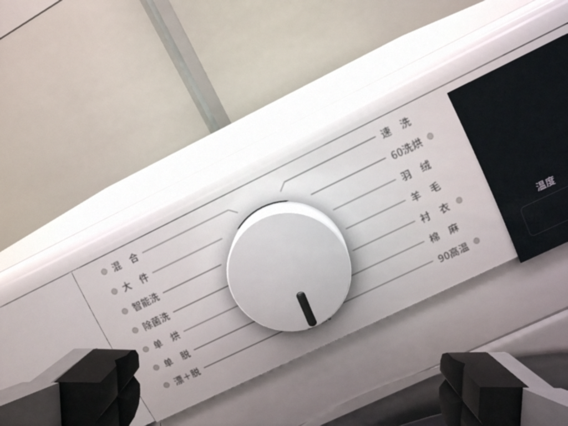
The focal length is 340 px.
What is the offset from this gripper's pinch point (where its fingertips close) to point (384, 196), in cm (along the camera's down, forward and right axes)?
(-4.9, 6.7, 4.4)

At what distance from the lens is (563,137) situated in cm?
15.0

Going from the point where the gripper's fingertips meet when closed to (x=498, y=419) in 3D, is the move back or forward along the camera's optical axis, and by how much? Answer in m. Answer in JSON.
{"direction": "back", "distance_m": 0.020}

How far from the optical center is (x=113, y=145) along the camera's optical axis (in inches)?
28.63

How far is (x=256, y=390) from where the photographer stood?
0.170 meters

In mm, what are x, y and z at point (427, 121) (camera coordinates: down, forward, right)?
(-41, 151, 64)

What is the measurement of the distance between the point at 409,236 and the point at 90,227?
0.551ft

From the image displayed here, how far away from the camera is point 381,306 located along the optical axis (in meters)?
0.161

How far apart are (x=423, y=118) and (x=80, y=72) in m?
0.744

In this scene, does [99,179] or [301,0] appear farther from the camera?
[99,179]

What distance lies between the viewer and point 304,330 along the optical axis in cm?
16.3

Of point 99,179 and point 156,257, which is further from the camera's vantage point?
point 99,179

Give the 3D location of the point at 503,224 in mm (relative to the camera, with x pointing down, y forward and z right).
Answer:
(5, 155, 101)

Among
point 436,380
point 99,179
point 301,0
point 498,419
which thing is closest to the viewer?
point 498,419

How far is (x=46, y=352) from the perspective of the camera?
0.544 feet

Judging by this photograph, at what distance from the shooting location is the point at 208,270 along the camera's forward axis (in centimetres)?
16.0

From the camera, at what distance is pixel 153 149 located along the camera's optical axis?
2.388 feet

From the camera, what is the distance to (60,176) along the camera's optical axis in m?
0.756

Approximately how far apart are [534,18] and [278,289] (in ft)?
0.531

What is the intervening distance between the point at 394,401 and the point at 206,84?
24.89 inches

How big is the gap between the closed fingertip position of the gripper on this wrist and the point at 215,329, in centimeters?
8.4

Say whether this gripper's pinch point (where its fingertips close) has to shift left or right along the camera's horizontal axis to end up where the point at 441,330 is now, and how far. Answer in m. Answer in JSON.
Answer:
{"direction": "right", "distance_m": 0.076}

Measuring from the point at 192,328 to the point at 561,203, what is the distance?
18.0 centimetres

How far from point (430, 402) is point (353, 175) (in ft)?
0.476

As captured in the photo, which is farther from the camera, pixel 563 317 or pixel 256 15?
pixel 256 15

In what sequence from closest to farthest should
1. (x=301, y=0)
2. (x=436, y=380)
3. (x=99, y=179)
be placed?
(x=436, y=380) → (x=301, y=0) → (x=99, y=179)

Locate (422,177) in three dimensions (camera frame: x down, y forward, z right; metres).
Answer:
(-0.016, 0.153, 0.063)
